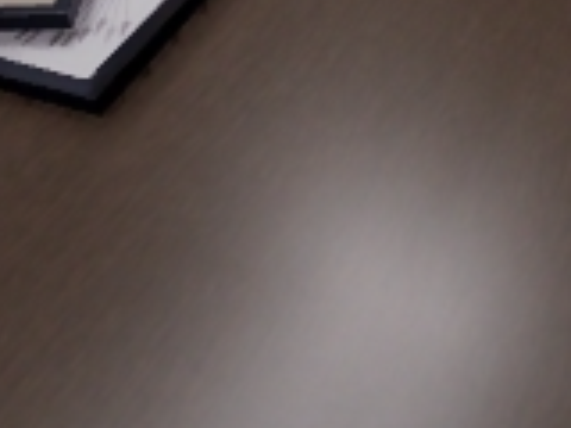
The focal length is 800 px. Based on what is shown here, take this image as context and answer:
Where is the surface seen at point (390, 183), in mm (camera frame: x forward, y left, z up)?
(496, -67, 19)

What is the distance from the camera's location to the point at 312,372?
41.8 centimetres

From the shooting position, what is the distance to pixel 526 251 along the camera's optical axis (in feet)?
1.472

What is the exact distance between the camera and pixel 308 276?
45.8 centimetres

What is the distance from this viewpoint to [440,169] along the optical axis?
49.9 centimetres

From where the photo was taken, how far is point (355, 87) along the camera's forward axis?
557 millimetres

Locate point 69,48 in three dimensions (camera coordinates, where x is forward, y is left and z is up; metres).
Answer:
(0.603, 0.140, 0.114)

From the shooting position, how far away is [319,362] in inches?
16.61

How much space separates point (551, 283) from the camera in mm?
432

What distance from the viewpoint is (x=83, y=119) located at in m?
0.564

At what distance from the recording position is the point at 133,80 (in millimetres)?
583
